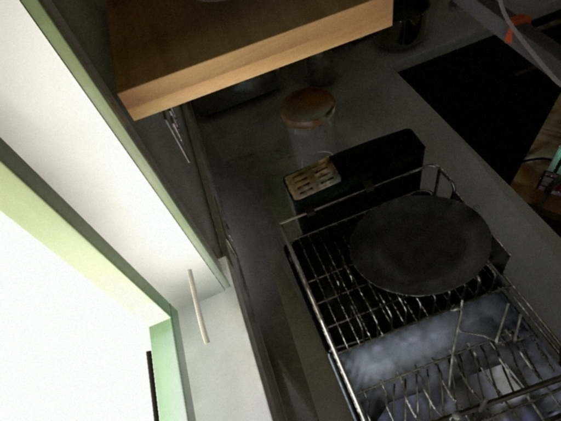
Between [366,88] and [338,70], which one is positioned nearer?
[366,88]

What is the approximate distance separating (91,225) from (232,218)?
1.701 feet

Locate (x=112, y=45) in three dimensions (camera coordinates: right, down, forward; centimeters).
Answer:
(-20.8, -20.5, 48.9)

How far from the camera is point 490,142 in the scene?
1.723 meters

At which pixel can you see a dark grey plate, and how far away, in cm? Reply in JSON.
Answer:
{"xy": [431, 232], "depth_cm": 69.0}

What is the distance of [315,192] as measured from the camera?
2.415 feet

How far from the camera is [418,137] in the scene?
1.018m

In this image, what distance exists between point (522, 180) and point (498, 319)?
56.6 centimetres

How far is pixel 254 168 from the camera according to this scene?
1068mm

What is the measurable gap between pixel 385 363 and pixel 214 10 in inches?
23.43

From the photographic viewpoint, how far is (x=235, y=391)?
0.574 meters

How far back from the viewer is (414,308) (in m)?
0.709

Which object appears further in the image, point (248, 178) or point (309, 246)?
point (248, 178)

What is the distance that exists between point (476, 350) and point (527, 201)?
56.6cm

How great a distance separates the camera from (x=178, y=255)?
56.6cm

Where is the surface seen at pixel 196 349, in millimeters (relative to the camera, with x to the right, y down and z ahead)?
(-133, 220, 625)

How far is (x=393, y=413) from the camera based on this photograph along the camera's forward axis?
0.574 metres

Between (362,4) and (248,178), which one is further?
(248,178)
